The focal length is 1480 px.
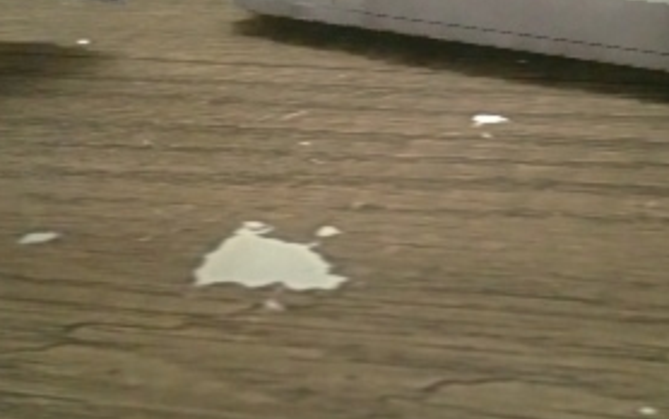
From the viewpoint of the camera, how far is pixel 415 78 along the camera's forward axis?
0.837 feet

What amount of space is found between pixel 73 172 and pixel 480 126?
6.3 centimetres

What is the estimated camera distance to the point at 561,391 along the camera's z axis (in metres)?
0.154

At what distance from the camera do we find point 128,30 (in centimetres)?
29.6

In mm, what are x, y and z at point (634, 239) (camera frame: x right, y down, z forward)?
(38, 4, 187)

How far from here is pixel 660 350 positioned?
160 mm

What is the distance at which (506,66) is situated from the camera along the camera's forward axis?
0.847ft

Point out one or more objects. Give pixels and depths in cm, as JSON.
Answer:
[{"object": "white remote control", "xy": [525, 1], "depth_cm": 25.1}]

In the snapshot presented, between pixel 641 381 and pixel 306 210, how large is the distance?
0.206 ft

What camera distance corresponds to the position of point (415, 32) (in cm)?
26.7

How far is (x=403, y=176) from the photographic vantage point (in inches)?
8.36

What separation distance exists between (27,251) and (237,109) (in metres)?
0.059

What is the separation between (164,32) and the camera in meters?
0.293

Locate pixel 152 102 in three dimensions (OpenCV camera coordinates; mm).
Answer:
(-31, -18, 252)
